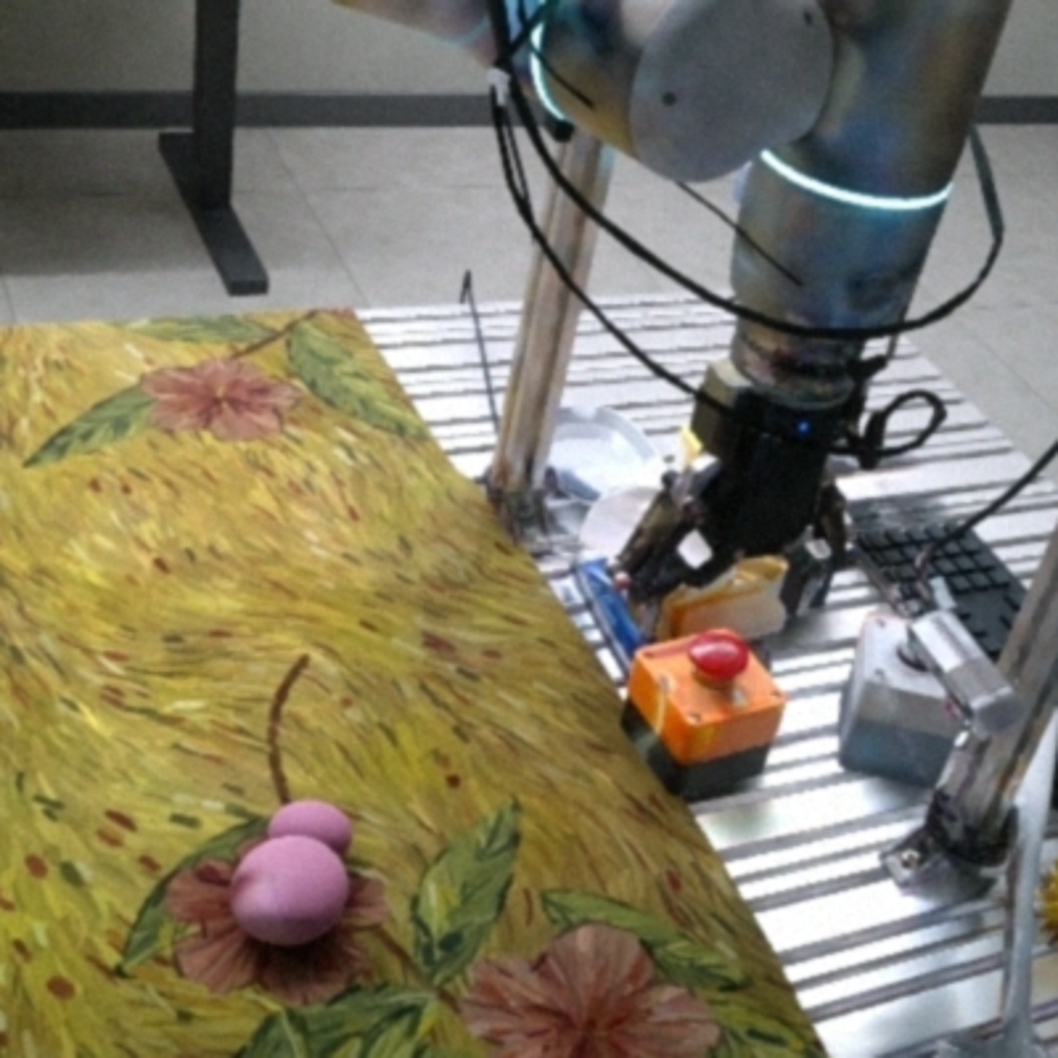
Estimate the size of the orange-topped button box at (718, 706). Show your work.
Actual size ~ 10.7 cm
Endpoints: (624, 733), (779, 689)
Size in pixels = sqrt((779 - 624)**2 + (733 - 689)**2) = 161 px
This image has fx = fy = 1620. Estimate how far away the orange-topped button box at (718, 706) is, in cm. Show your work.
Distance = focal length * actual size / size in pixels = 1620 * 10.7 / 161 = 107.7 cm
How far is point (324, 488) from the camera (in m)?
1.218
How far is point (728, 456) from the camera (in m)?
0.886
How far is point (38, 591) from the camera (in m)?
1.069
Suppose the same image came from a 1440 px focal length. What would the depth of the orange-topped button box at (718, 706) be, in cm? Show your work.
Distance = focal length * actual size / size in pixels = 1440 * 10.7 / 161 = 95.7 cm
